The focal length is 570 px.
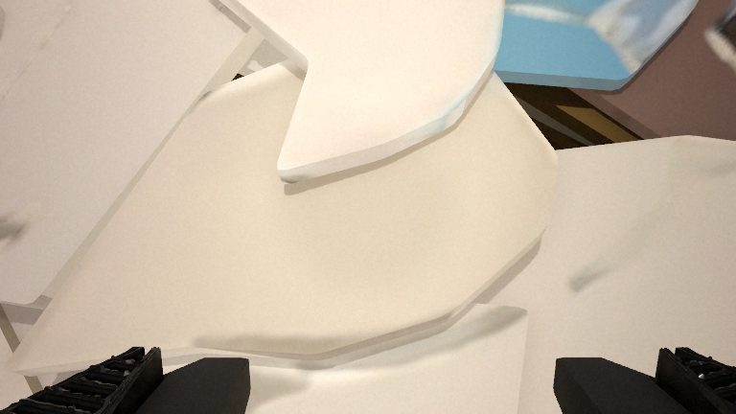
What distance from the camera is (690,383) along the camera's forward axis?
0.305 ft

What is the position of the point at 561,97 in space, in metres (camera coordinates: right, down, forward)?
(0.099, -0.056, 0.292)

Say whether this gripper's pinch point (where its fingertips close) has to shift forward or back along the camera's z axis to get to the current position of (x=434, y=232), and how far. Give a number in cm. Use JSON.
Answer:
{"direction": "forward", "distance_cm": 8.8}

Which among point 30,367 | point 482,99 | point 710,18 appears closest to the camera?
point 30,367

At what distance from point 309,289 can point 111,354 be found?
7.3cm

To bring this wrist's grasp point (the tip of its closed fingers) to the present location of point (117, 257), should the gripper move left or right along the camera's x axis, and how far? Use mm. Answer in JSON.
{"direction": "left", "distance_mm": 103}

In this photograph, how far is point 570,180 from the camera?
238 millimetres

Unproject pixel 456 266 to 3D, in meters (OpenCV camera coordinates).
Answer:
(0.032, 0.022, 0.206)

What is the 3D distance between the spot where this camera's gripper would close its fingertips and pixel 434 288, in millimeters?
80

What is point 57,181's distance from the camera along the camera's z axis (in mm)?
238

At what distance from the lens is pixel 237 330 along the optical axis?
20.3cm

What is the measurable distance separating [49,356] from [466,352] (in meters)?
0.150

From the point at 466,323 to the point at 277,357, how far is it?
0.232 ft

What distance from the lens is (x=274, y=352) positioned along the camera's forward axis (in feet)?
0.652

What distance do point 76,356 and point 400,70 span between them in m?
0.160

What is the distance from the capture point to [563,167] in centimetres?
24.0

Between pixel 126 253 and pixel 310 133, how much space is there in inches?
3.31

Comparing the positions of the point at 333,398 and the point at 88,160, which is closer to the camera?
the point at 333,398

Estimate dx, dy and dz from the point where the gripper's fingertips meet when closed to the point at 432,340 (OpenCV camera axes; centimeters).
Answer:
(1.7, 1.8, 8.8)

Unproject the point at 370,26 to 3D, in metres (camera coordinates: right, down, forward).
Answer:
(0.001, -0.074, 0.235)

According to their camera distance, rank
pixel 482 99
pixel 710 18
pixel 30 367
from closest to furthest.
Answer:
1. pixel 30 367
2. pixel 482 99
3. pixel 710 18

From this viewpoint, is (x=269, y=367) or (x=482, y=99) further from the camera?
(x=482, y=99)

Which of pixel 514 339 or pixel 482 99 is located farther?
pixel 482 99

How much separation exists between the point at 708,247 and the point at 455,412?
118mm

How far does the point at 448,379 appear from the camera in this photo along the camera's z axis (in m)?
0.208

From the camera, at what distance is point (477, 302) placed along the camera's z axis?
0.743 feet

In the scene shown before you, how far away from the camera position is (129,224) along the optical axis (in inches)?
8.83
